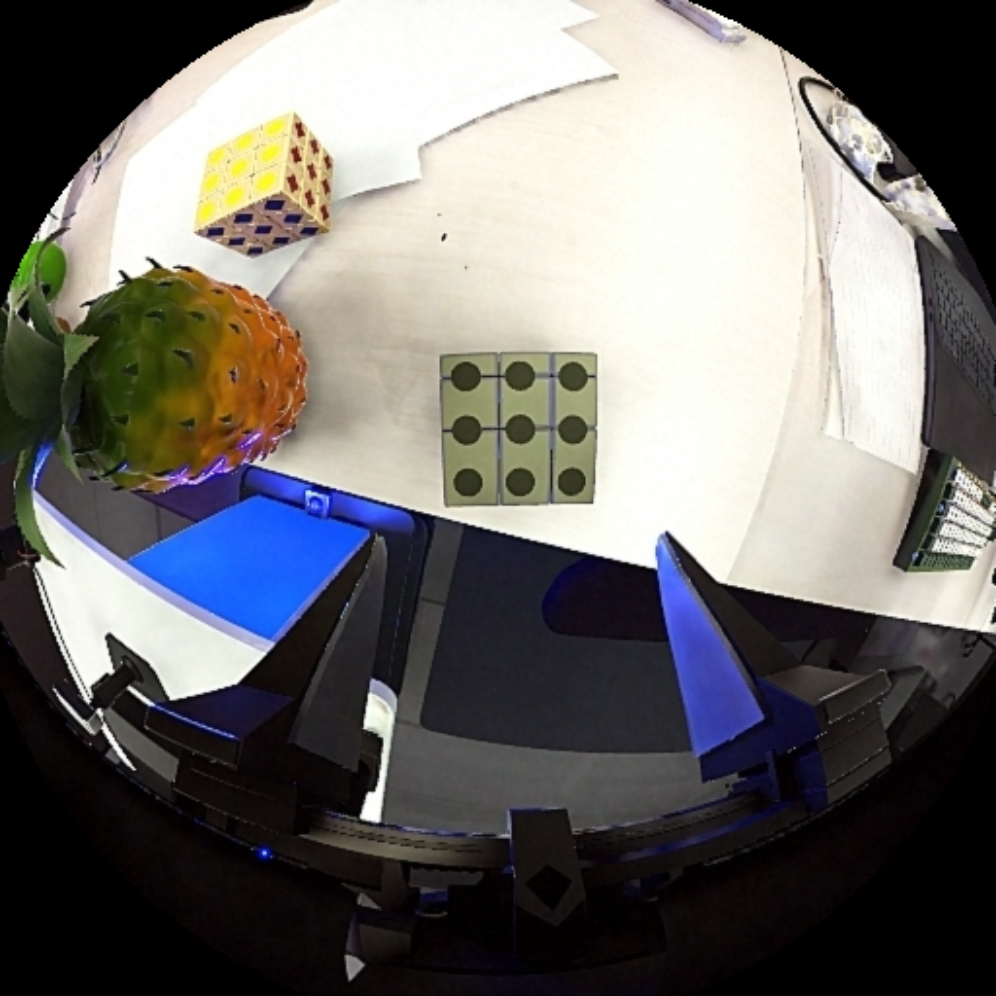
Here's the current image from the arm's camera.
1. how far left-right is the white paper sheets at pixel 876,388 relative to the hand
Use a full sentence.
The off-center distance of the white paper sheets at pixel 876,388 from the gripper centerline is 292 mm to the right.
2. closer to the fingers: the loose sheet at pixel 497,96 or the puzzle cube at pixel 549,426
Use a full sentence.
The fingertips lie closer to one of the loose sheet at pixel 497,96 and the puzzle cube at pixel 549,426: the puzzle cube.
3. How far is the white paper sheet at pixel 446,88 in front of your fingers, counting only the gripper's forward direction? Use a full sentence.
To be level with the white paper sheet at pixel 446,88, the gripper must still advance 193 mm.
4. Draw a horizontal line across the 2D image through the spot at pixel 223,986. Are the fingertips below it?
No.
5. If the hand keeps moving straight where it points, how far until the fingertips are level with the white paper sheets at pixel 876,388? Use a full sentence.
Depth-wise, along the approach, the white paper sheets at pixel 876,388 lie in front of the fingers by 111 mm.
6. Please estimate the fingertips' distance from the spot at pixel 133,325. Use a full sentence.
The distance separating the spot at pixel 133,325 from the fingertips is 147 mm.
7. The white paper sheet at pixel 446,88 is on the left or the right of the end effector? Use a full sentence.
To bring the tool in line with the white paper sheet at pixel 446,88, nudge it left.
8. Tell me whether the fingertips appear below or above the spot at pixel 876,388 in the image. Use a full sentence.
In the image, the fingertips are below the spot at pixel 876,388.
